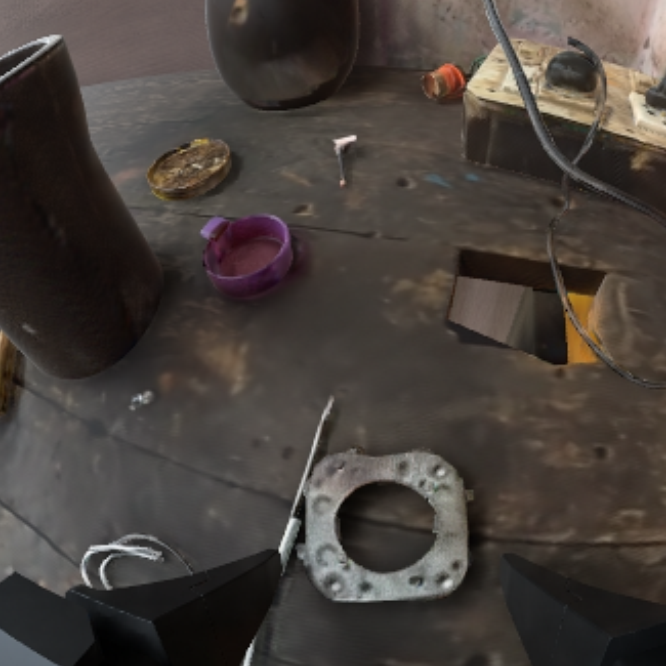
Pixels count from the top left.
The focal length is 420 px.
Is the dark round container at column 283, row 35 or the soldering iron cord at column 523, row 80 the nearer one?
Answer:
the soldering iron cord
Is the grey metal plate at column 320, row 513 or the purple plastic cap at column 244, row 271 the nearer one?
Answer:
the grey metal plate
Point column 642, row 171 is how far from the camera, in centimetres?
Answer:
21.9 cm
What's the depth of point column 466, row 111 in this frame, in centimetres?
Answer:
26.1 cm
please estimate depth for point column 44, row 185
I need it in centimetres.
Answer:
14.7 cm
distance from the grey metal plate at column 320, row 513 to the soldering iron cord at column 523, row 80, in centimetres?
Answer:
24.8 cm
